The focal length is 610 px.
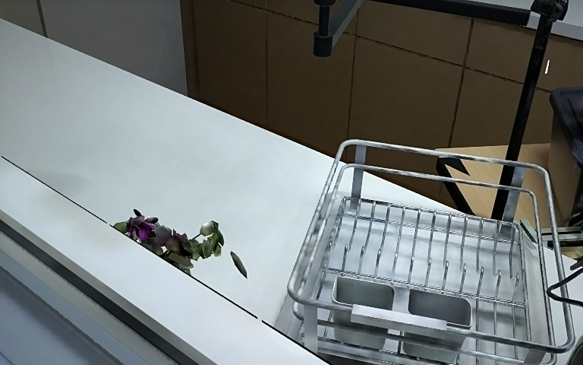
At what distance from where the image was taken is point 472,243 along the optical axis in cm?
97.9

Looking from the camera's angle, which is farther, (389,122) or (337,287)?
(389,122)

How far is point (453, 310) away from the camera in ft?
2.33

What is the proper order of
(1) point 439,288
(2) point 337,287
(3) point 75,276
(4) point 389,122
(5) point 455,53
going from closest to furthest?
(3) point 75,276
(2) point 337,287
(1) point 439,288
(5) point 455,53
(4) point 389,122

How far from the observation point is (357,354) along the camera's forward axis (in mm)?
789

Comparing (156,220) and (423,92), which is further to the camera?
(423,92)

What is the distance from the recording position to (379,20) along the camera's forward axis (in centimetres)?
228.4

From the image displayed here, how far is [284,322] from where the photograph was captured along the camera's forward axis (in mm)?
828

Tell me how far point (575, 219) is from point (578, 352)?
1.700 ft

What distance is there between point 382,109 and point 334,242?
159.5 centimetres

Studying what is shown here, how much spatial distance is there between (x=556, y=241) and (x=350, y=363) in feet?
1.00

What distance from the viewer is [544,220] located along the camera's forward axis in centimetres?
136.7

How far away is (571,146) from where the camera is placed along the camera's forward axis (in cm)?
126.5

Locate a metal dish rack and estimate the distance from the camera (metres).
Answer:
(312, 305), 0.690 metres

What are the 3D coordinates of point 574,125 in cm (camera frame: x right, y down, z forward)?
(61.3, -12.3, 133.0)

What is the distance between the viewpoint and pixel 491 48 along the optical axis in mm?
2055

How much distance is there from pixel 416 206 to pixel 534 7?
0.40 m

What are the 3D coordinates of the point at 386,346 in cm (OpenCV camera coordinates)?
(12.4, 21.4, 80.2)
